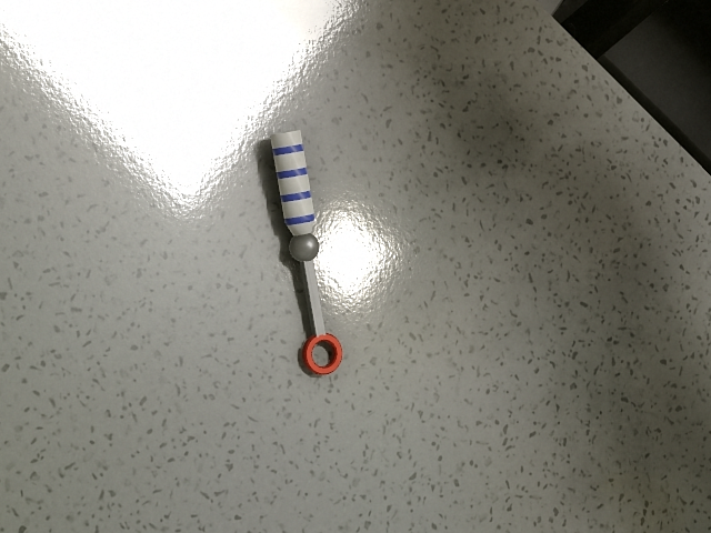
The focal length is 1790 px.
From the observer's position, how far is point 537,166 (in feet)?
2.722

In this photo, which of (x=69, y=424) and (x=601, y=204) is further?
(x=601, y=204)

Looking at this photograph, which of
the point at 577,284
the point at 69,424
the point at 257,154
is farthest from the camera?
the point at 577,284

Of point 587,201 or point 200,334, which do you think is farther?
point 587,201

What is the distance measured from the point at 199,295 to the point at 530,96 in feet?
0.626

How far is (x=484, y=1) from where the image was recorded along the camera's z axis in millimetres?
824

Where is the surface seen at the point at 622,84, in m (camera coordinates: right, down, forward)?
(0.219, -0.149, 1.477)

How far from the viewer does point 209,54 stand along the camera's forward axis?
2.493 ft

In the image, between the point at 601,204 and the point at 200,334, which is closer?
the point at 200,334

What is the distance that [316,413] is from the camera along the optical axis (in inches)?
30.28

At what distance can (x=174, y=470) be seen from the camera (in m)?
0.738

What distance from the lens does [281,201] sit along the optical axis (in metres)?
0.762

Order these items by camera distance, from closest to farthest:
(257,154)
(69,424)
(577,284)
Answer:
(69,424)
(257,154)
(577,284)

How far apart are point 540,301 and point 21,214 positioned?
246mm

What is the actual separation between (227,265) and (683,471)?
0.251 m

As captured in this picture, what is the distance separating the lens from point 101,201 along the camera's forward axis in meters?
0.733

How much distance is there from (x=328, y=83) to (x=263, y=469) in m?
0.170

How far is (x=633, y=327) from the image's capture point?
0.847 metres

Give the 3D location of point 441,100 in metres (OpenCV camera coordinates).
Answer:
(0.039, -0.075, 0.809)

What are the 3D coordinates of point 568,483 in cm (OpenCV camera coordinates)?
(9.7, 9.9, 82.4)

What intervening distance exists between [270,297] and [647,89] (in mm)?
900

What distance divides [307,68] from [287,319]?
0.110 meters

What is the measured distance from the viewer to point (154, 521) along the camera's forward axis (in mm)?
733
